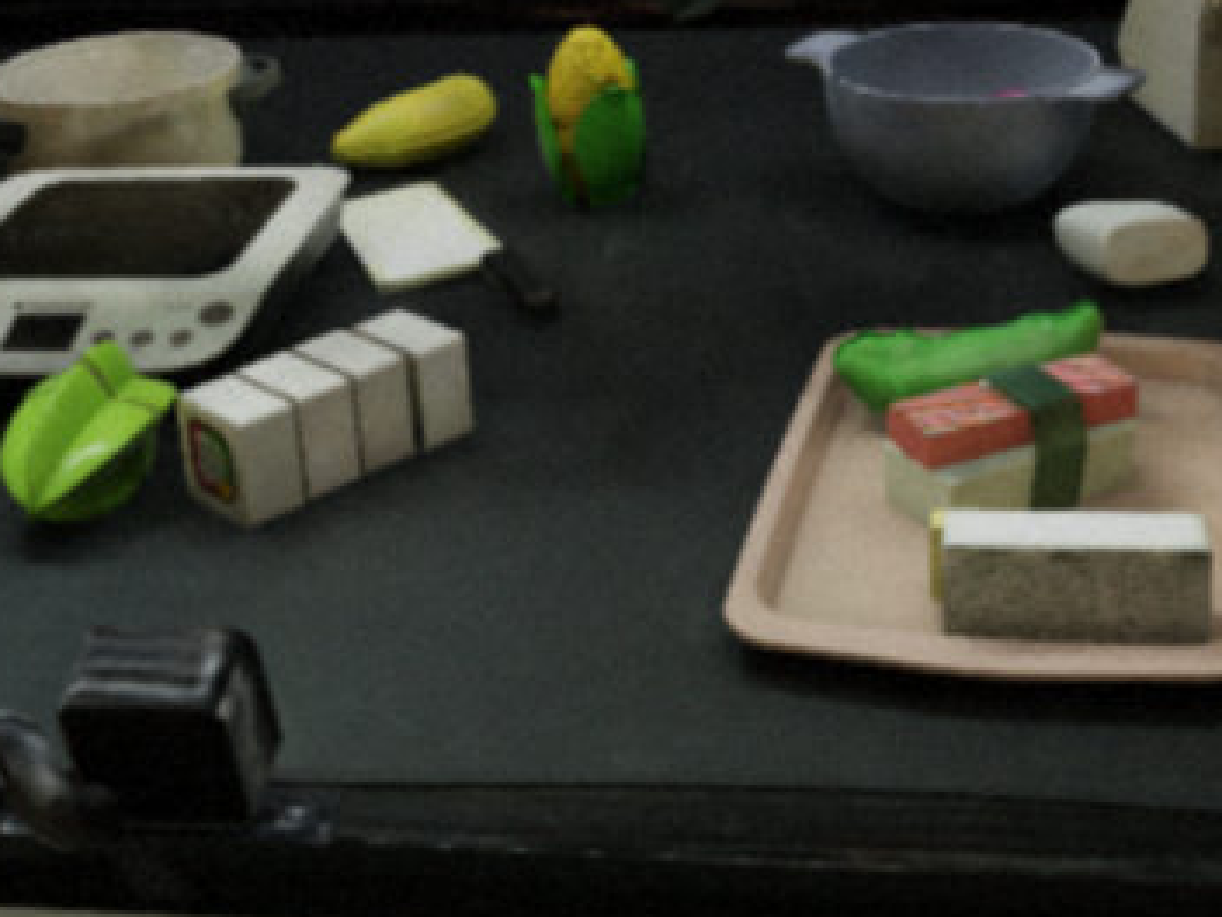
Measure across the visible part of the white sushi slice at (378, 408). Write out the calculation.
True size ≈ 5.0 cm
Opposite edges: (333, 333), (408, 458)
Apparent size = √((408 - 333)² + (458 - 333)²) = 146 px
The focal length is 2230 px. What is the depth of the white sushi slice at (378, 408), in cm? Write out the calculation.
Depth = focal length · true size / apparent size = 2230 · 5.0 / 146 = 76.4 cm
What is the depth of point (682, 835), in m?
0.555
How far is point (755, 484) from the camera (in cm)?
72.7
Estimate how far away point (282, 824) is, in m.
0.568
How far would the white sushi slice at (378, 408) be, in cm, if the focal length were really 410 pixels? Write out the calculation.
Depth = focal length · true size / apparent size = 410 · 5.0 / 146 = 14.0 cm
